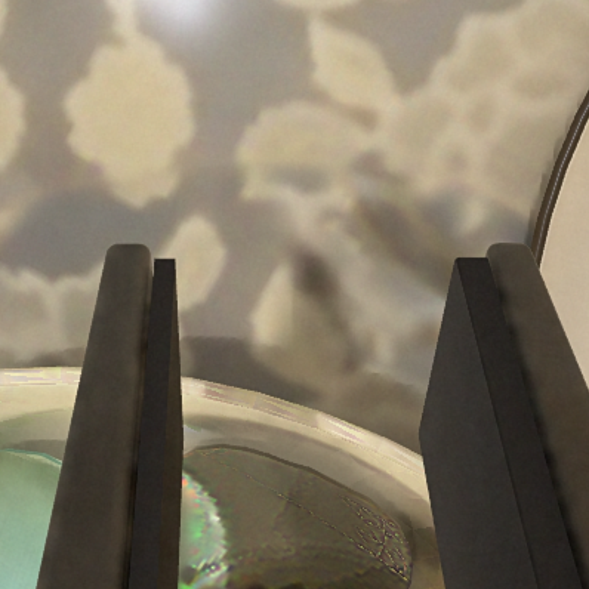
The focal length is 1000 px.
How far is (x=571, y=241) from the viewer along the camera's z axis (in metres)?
0.19

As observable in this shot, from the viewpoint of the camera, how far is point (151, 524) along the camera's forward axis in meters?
0.07

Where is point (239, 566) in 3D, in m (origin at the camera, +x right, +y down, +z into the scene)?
(-0.012, 0.057, 0.213)

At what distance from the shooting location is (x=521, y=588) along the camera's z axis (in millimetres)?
77

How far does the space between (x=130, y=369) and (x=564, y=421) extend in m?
0.04

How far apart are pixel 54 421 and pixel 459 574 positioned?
0.12 meters

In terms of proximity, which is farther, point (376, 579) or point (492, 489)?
point (376, 579)

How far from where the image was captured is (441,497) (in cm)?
10.4

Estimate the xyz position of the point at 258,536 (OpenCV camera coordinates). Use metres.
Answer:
(-0.008, 0.050, 0.208)

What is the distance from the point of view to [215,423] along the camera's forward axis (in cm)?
19.3

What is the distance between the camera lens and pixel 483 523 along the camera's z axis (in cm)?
8.8

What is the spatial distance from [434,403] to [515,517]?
0.098 ft

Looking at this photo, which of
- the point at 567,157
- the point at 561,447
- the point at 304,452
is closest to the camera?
the point at 561,447

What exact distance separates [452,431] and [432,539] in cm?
10.8

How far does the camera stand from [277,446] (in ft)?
0.64

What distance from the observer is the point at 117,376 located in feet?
0.27

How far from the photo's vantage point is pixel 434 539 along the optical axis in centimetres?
20.0

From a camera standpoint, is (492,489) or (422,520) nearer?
(492,489)

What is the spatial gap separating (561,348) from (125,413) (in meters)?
0.04

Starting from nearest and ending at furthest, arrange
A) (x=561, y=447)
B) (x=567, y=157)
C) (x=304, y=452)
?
(x=561, y=447) < (x=567, y=157) < (x=304, y=452)

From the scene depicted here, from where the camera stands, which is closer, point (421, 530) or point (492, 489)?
point (492, 489)

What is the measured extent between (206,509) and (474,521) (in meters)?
0.12

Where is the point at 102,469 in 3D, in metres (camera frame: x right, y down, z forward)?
(-0.015, 0.013, 0.076)
